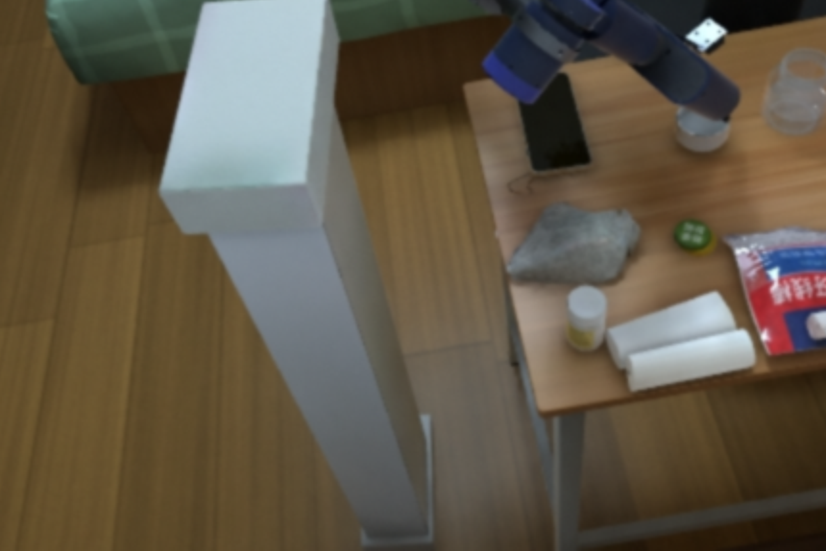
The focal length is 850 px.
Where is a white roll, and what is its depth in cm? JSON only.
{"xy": [667, 365], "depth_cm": 82.6}
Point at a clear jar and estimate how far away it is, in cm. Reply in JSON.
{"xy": [786, 100], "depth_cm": 98.1}
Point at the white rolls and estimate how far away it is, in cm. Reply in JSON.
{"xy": [709, 319], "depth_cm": 85.5}
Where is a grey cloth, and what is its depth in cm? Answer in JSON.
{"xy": [575, 252], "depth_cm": 92.6}
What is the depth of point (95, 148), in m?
2.22
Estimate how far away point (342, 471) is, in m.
1.23
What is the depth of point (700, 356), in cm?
82.7
